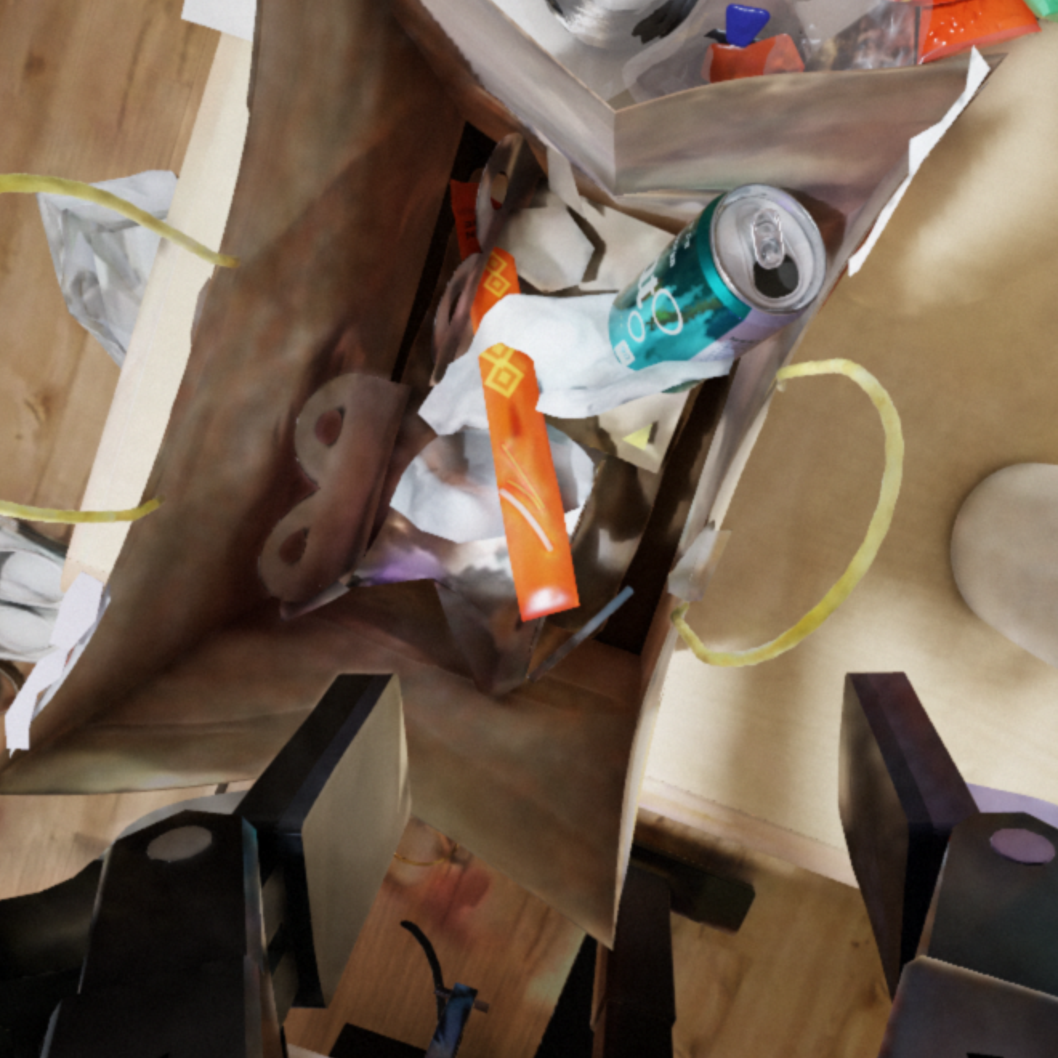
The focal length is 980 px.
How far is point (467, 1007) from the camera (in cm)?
75.9
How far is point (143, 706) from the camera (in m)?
0.372
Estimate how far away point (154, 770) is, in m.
0.314
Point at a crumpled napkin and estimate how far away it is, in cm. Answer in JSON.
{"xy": [553, 340], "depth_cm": 45.7}
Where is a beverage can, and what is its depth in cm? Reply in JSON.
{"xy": [694, 279], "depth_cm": 38.5}
